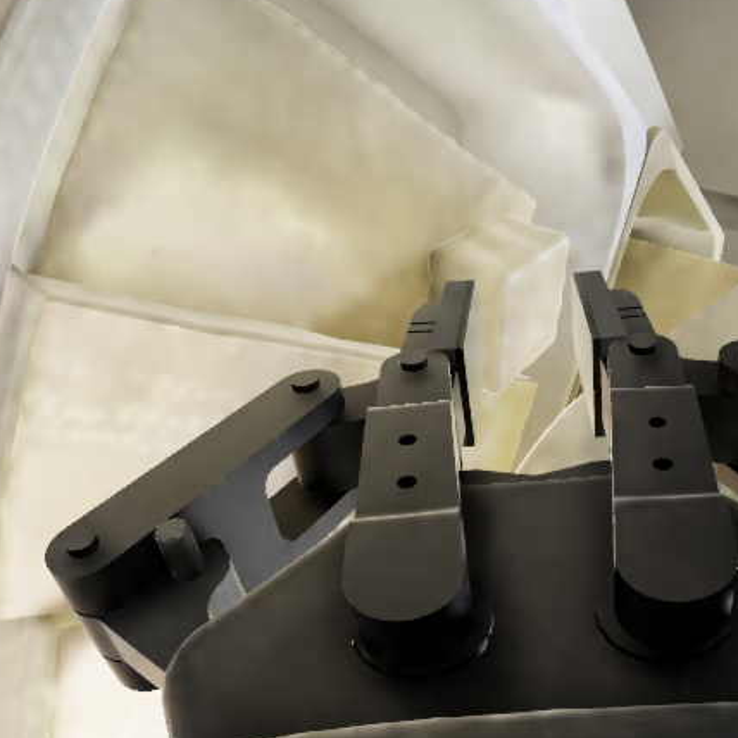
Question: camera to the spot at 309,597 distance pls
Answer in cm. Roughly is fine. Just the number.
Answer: 8

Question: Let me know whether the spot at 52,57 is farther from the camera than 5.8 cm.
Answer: Yes

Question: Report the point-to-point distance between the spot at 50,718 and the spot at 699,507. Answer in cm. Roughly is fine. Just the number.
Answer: 15

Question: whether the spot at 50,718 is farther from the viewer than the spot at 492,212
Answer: No

